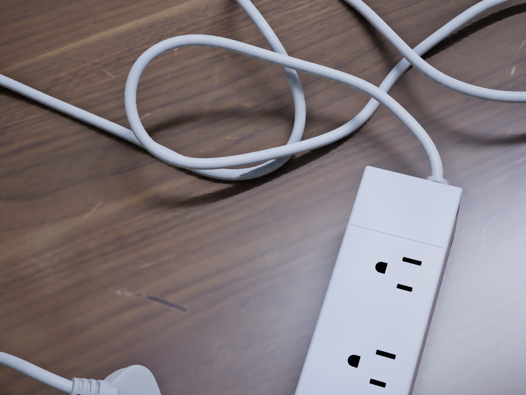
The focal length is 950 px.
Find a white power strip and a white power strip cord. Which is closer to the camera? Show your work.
White power strip: at (391, 269), depth ≈ 41.7 cm
White power strip cord: at (213, 170), depth ≈ 49.7 cm
Comparison: 41.7 < 49.7
Answer: white power strip
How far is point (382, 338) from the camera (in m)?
0.40
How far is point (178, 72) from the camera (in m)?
0.53
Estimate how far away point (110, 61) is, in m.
0.54
